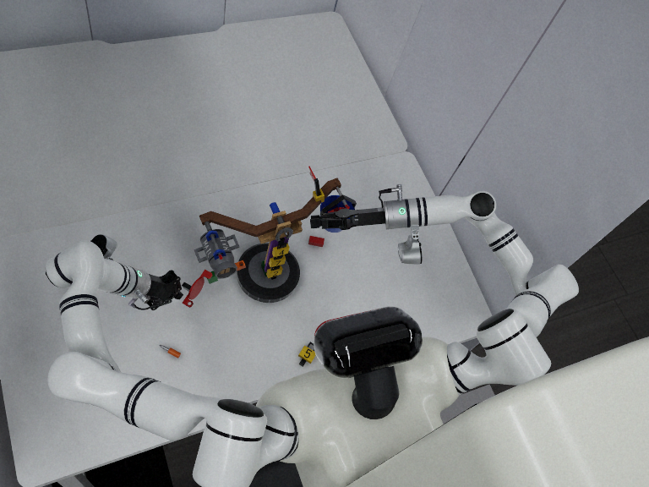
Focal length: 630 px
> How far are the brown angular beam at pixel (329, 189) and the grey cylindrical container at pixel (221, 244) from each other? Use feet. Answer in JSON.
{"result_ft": 1}
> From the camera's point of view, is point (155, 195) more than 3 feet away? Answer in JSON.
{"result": true}
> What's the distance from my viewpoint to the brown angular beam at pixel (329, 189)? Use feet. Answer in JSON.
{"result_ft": 5}
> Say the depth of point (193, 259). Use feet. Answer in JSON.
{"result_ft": 5}
